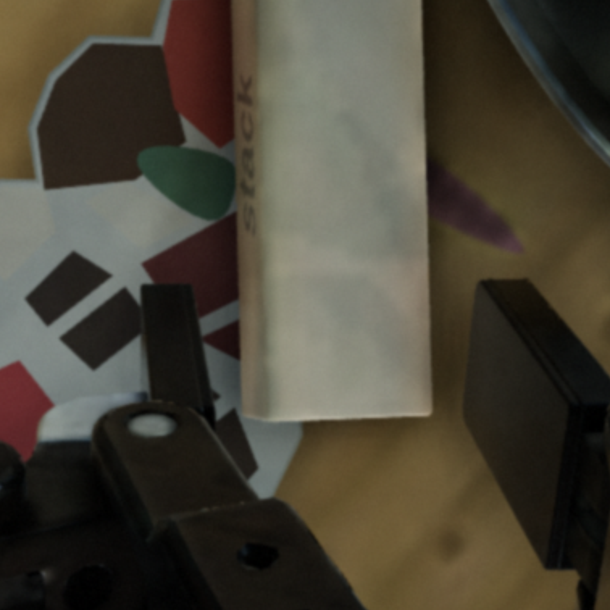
In this image, the depth of pixel column 128, row 370 is roughly 0.185m.
The distance between the camera and the cream wooden block at column 320, row 107 comes out to 0.176m.
The range offset of pixel column 547, row 223 beyond pixel column 18, row 493 is 0.083m.
Measured from the camera, pixel column 168, row 31 is 0.187m away.
